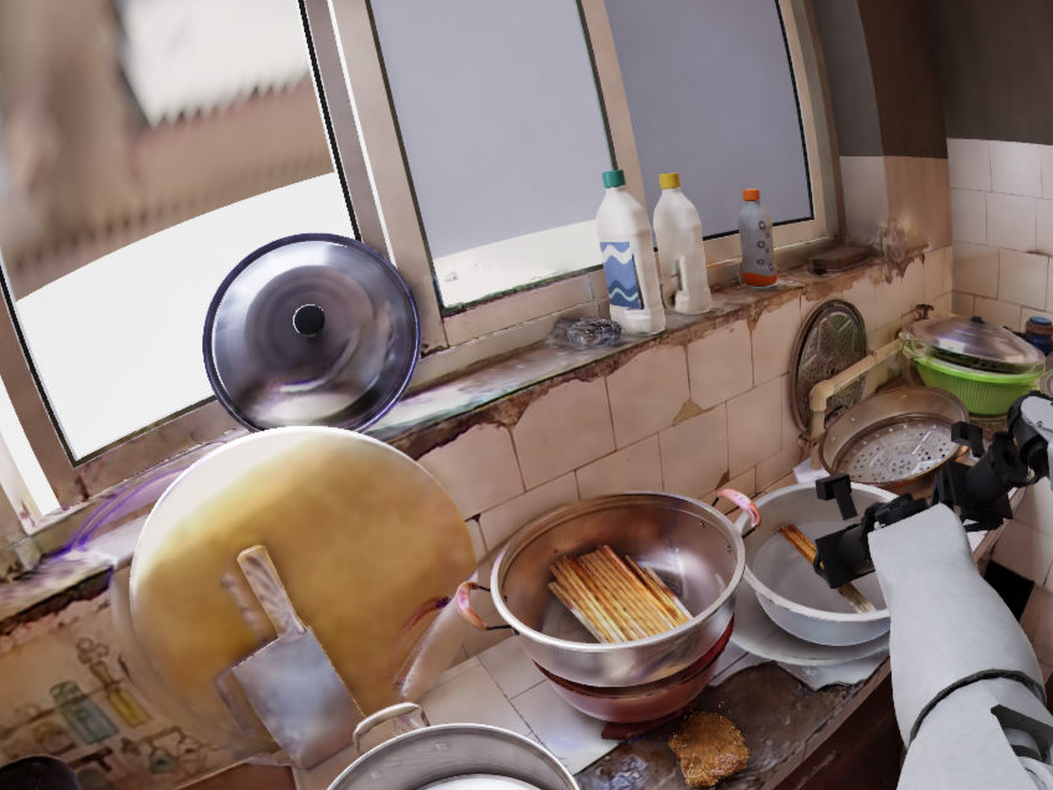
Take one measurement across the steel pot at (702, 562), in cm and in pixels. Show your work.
Real span: about 30.2 cm
Opposite edges: (457, 591), (737, 587)
Apparent span = sqrt((737 - 457)^2 + (591 - 587)^2) = 280 px
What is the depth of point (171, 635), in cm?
53.8
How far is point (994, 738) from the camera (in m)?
0.181
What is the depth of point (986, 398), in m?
0.869
